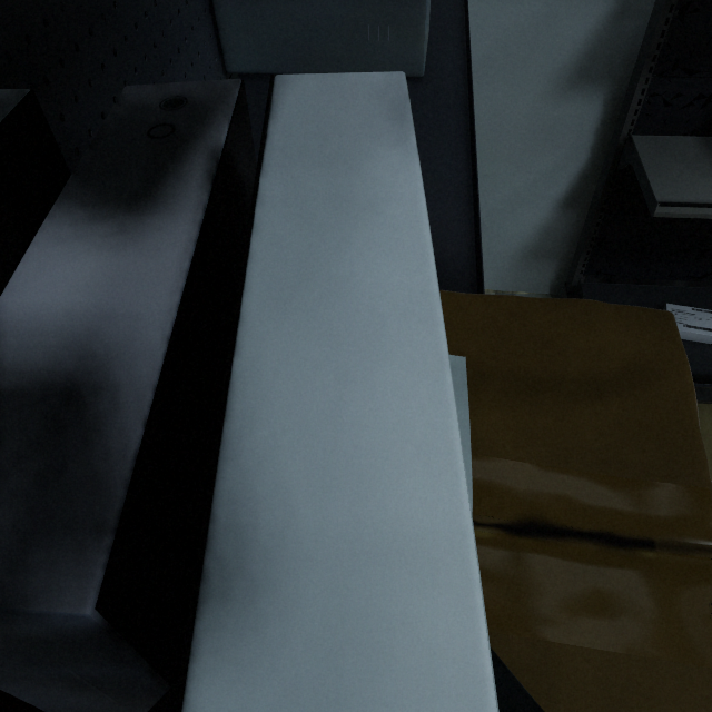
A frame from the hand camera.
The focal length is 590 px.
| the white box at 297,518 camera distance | 6.9 centimetres |
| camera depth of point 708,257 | 168.9 centimetres |
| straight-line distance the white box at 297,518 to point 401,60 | 69.7 centimetres |
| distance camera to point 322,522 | 6.9 centimetres |
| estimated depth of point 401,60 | 66.7 centimetres |
